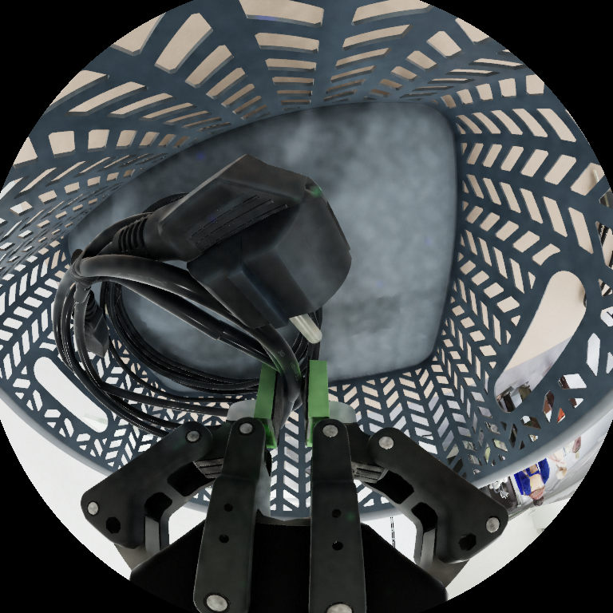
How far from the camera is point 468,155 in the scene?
7.3 centimetres

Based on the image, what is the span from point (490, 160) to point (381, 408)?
0.199 m

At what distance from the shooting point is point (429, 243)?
11.7 cm

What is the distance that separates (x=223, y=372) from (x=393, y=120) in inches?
8.80

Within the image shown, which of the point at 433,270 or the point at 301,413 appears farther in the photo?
the point at 301,413

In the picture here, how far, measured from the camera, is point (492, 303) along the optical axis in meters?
0.089

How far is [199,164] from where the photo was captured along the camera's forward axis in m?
0.090

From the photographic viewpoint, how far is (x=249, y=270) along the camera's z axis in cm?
4.2

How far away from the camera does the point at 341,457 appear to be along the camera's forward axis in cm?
5.6

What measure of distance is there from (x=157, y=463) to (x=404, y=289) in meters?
0.155

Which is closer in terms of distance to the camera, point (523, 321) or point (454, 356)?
point (523, 321)

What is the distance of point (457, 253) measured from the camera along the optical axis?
0.115 meters

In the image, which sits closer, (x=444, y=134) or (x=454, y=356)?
(x=444, y=134)

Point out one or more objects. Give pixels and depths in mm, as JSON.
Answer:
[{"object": "grey plastic basket", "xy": [413, 227], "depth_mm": 112}, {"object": "black coiled cable", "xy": [260, 257], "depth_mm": 40}]

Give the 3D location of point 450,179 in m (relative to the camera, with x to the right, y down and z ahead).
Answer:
(0.080, -0.070, 0.093)

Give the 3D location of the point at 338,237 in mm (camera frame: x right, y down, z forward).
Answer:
(7, -15, 48)

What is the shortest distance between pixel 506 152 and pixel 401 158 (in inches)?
2.10

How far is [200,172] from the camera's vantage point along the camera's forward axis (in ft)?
0.304
